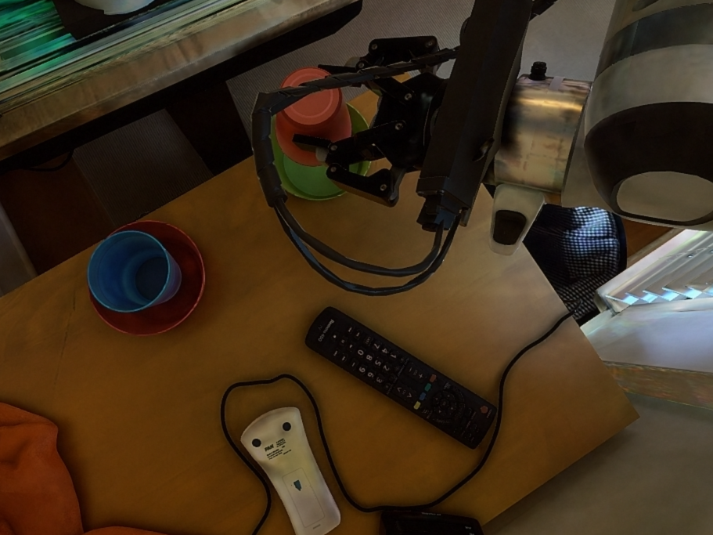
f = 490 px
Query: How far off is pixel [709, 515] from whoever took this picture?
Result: About 39.7 cm.
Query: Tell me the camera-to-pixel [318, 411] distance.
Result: Its depth is about 52.9 cm.
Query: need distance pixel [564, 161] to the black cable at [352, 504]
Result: Around 39.8 cm.
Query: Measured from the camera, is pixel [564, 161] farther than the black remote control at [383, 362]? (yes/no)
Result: no
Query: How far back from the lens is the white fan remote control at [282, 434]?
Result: Estimated at 49.3 cm.
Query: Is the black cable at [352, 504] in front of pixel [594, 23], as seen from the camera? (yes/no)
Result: yes
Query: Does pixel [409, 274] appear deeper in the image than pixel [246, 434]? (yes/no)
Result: no
